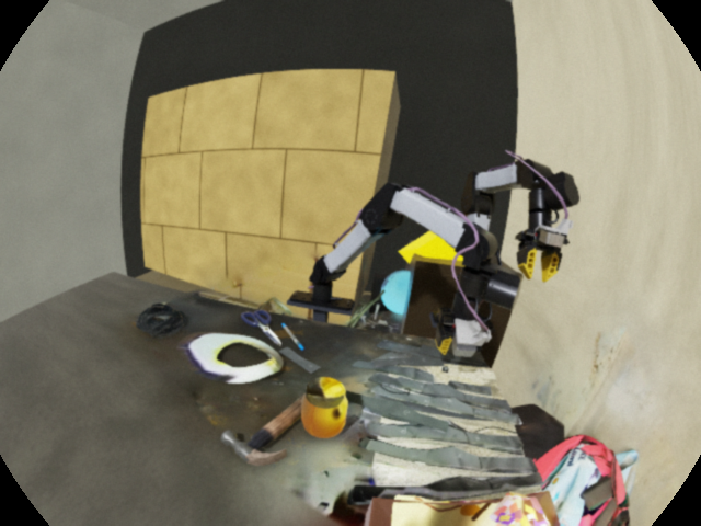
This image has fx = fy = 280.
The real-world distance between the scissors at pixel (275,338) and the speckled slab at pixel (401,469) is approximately 17.5 inches.
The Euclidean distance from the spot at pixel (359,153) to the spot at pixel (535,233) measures 30.6 inches.
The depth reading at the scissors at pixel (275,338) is 26.1 inches.
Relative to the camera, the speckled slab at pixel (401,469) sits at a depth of 13.0 inches.
